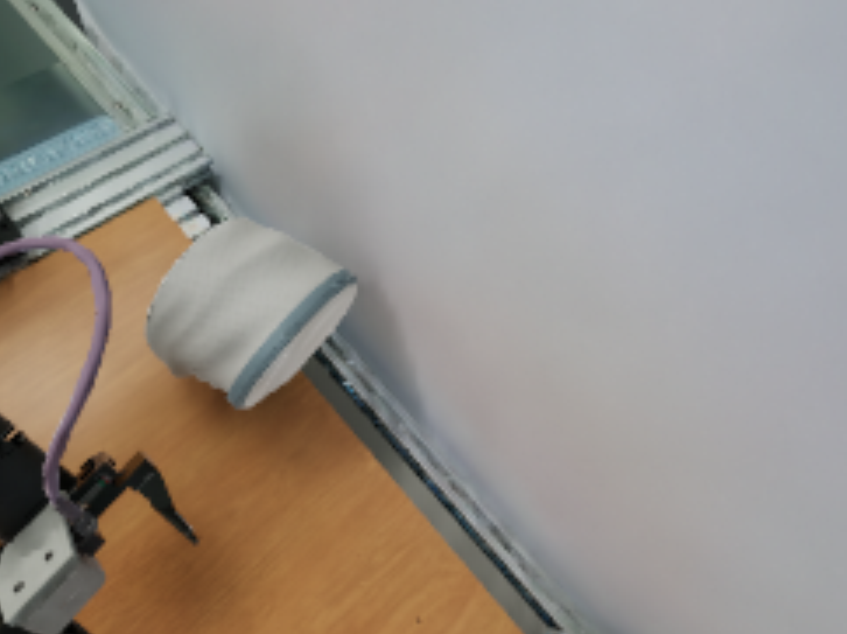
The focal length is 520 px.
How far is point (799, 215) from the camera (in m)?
0.191
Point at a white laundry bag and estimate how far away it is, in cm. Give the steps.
Pixel: (239, 313)
Opposite edges: (201, 381), (290, 238)
Size in pixels = sqrt((290 - 201)^2 + (381 - 238)^2) = 168 px
True size: about 14.4 cm
Distance = focal length * true size / size in pixels = 520 * 14.4 / 168 = 44.6 cm
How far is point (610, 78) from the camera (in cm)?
21.5
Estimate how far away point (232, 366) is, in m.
0.420
